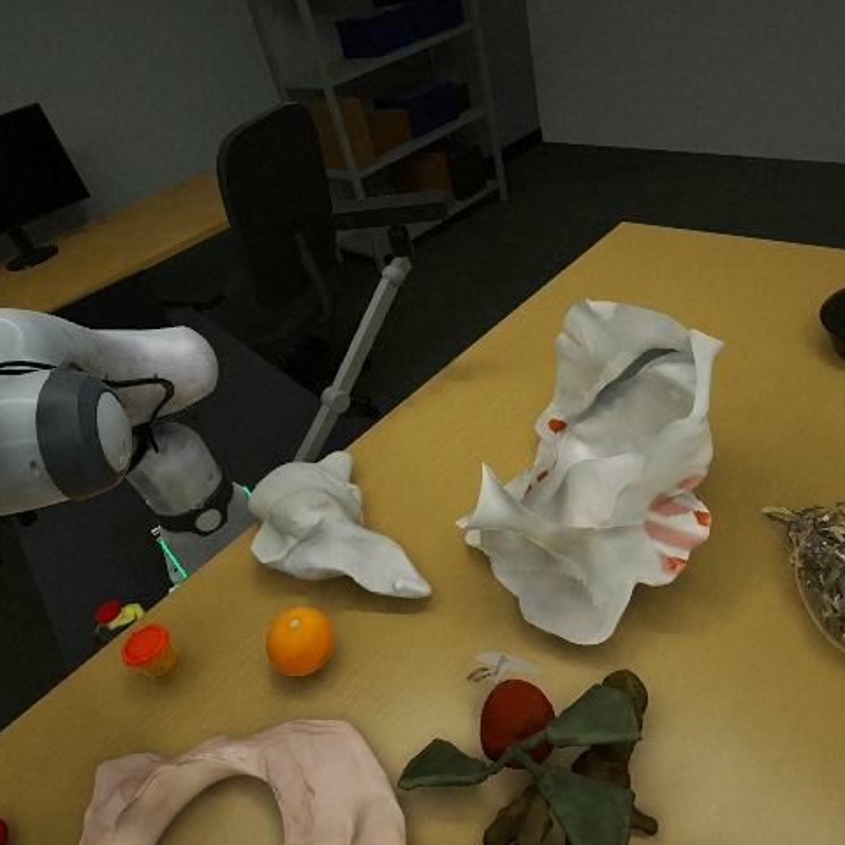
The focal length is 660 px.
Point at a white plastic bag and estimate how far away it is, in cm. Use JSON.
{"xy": [567, 513], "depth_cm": 80.2}
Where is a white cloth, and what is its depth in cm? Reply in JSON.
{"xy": [333, 541], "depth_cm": 79.2}
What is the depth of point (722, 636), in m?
0.67
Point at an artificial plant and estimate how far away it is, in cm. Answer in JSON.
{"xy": [574, 801], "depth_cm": 51.0}
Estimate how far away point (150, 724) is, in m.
0.72
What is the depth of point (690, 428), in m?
0.67
